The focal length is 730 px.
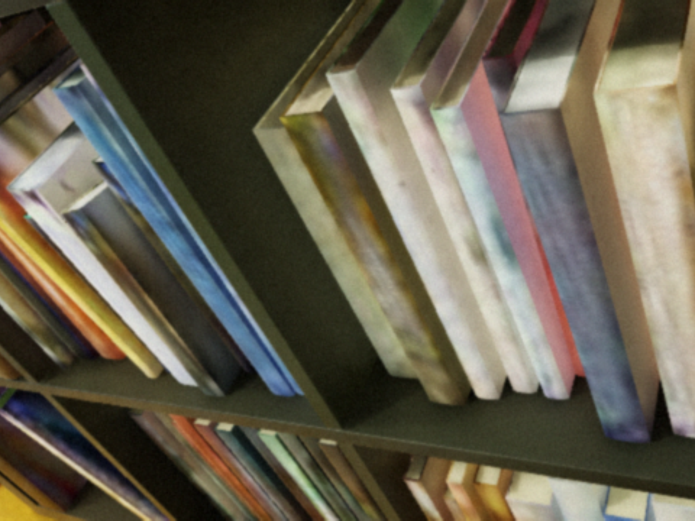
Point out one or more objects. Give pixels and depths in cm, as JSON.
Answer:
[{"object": "book", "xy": [154, 423], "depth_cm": 80.6}]

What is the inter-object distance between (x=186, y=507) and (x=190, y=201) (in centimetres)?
59.3

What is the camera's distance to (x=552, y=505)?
55.8cm

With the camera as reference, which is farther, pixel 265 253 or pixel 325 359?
pixel 325 359

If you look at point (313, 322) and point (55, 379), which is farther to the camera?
point (55, 379)

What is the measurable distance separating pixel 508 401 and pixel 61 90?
1.114 feet

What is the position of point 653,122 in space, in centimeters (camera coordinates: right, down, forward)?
(12.2, -5.5, 29.0)

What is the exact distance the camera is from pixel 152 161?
1.285 ft

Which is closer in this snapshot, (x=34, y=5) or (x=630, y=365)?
(x=34, y=5)

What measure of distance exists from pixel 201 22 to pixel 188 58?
0.079 feet

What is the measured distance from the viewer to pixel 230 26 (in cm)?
42.5

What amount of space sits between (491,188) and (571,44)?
82 millimetres

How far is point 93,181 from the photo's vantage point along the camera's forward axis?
21.07 inches

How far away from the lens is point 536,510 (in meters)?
0.564

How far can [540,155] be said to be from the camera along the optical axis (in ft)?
1.027

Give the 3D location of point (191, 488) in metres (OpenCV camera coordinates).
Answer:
(-0.189, 0.276, 0.895)

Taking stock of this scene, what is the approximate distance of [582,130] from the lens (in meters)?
0.322

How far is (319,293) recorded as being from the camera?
1.648 ft
